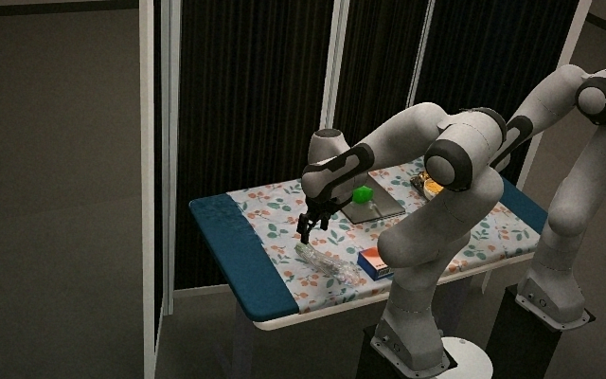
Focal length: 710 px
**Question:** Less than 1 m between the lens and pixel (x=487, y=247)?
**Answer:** no

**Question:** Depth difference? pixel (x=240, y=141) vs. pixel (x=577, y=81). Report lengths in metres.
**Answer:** It's 0.76 m farther away.

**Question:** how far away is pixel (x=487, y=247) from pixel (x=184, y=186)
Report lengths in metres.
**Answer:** roughly 1.10 m

